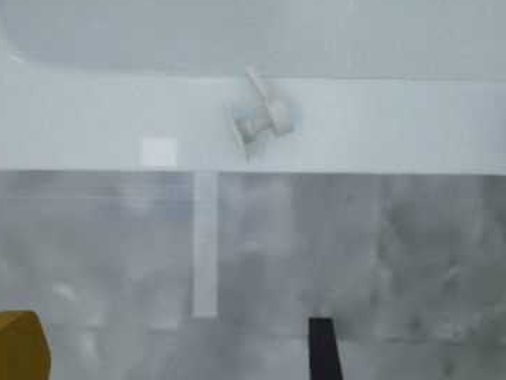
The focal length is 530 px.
What's the approach distance from the fingertips to point (16, 61)?
About 11.5 inches.
Quick one: lateral offset from the jaws to point (16, 61)?
It comes to 8.2 inches left.
